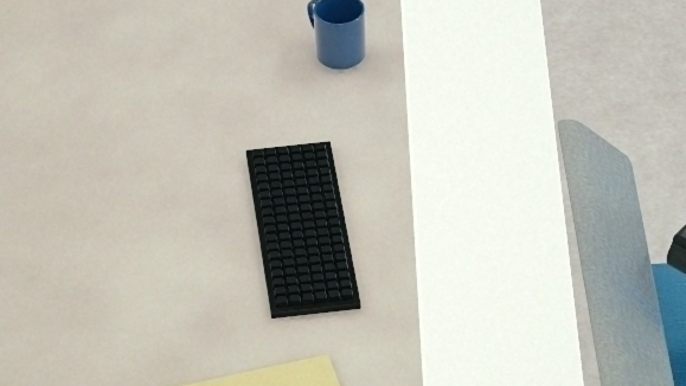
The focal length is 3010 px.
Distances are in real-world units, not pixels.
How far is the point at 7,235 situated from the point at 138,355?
0.332 m

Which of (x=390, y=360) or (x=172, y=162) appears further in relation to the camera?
(x=172, y=162)

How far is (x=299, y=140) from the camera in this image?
460.6 cm

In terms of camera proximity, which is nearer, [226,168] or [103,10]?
[226,168]

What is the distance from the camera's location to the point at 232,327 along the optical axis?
430.9cm

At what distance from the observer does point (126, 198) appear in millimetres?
4521

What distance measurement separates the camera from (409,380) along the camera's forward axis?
4.218m

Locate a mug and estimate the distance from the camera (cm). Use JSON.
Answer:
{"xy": [343, 23], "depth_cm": 475.5}

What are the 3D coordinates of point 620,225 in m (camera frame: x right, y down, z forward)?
(0.402, 0.047, 4.359)

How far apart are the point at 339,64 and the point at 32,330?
71.4 cm

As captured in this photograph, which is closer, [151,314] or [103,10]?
[151,314]

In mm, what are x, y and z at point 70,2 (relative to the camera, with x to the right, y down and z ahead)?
(-441, -308, 4876)

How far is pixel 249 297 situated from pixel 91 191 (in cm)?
34.1

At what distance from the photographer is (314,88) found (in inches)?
184.92

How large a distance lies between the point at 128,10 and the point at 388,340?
0.870m

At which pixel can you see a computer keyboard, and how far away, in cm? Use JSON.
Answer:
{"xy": [311, 261], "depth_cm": 437.6}

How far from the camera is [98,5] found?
4869mm

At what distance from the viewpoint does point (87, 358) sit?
4272 mm

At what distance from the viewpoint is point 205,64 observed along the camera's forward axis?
4.749 metres
